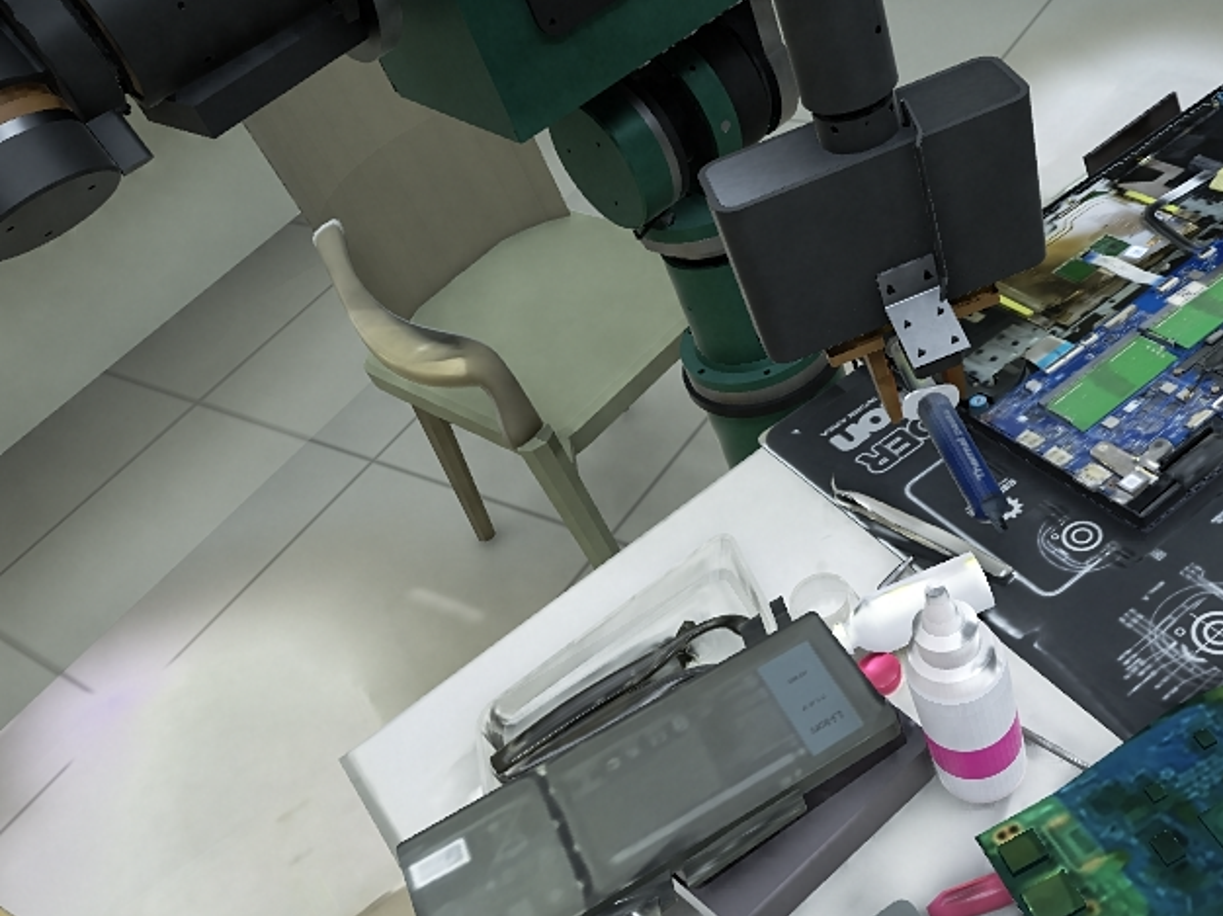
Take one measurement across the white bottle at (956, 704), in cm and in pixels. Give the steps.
Physical size ~ 3.9 cm
Opposite edges: (918, 714), (1013, 690)
Apparent size = sqrt((1013 - 918)**2 + (714 - 690)**2) = 98 px
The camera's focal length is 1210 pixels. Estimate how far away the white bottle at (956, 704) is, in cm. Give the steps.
Distance from the camera = focal length * physical size / apparent size = 1210 * 3.9 / 98 = 48.2 cm
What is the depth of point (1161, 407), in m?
0.632
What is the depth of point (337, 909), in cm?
159.1
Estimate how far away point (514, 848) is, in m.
0.501
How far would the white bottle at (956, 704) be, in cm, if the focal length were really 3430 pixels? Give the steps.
Distance from the camera = focal length * physical size / apparent size = 3430 * 3.9 / 98 = 136.5 cm
